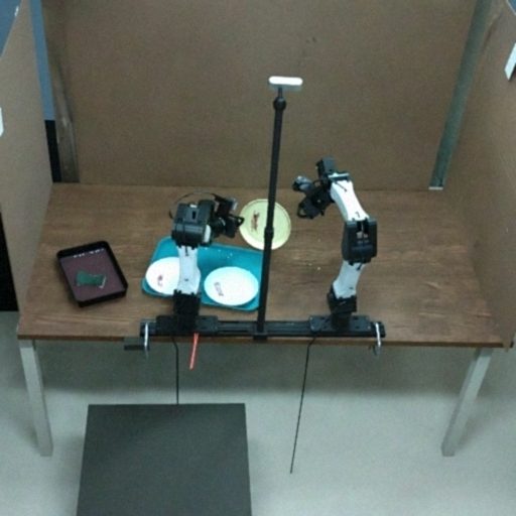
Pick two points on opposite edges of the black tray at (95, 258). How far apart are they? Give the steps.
Physical span ~ 18.5 cm
Edges: (67, 283), (117, 263)
Span in the image = sqrt((117 - 67)**2 + (283 - 263)**2) = 54 px
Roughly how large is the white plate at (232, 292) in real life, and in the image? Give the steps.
Physical span ~ 18.1 cm
Edges: (204, 286), (257, 286)
Span in the image = 257 - 204 = 53 px
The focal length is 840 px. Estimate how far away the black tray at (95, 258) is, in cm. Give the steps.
Distance from the camera = focal length * physical span / span in the image = 840 * 18.5 / 54 = 287.8 cm
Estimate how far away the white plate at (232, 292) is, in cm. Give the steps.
Distance from the camera = focal length * physical span / span in the image = 840 * 18.1 / 53 = 286.9 cm
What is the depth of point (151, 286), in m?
2.83
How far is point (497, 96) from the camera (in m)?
2.80
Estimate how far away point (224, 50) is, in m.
2.91
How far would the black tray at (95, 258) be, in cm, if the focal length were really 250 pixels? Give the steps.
Distance from the camera = focal length * physical span / span in the image = 250 * 18.5 / 54 = 85.6 cm
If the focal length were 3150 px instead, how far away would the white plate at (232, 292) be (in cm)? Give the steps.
Distance from the camera = focal length * physical span / span in the image = 3150 * 18.1 / 53 = 1075.8 cm
